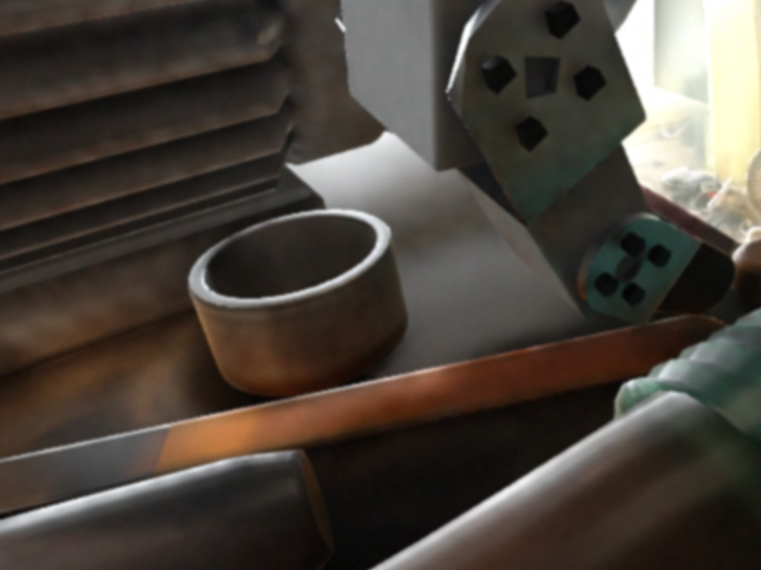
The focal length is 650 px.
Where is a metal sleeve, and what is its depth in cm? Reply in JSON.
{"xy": [335, 273], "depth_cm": 18.0}
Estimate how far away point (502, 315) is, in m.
0.166
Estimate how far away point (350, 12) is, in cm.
9.7
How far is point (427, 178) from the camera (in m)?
0.260
